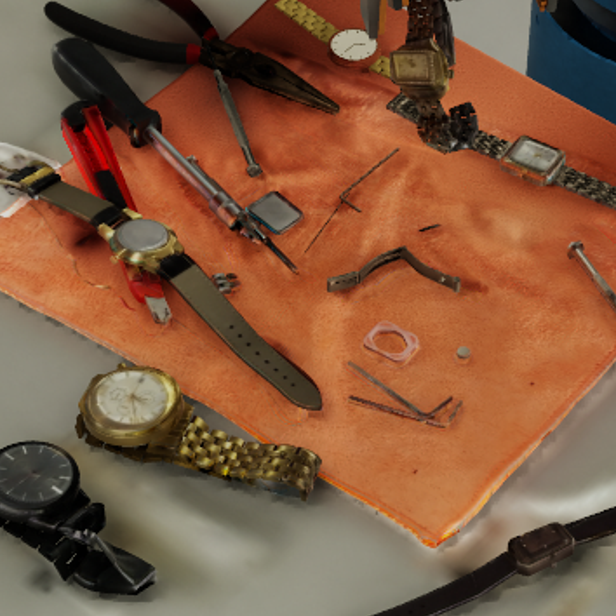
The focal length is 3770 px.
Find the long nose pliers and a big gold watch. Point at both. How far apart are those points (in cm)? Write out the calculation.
Long nose pliers: at (258, 72), depth ≈ 190.2 cm
Big gold watch: at (127, 406), depth ≈ 172.2 cm
Offset in the image plane ≈ 16.9 cm
Depth offset = 190.2 - 172.2 = 18.0 cm
Distance = sqrt(offset in the image plane^2 + depth offset^2) = sqrt(16.9^2 + 18.0^2) = 24.7 cm
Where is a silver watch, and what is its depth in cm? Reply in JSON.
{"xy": [522, 152], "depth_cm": 185.6}
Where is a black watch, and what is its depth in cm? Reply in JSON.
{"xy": [37, 493], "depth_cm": 168.9}
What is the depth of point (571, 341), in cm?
177.7
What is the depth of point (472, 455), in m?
1.73
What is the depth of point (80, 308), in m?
1.79
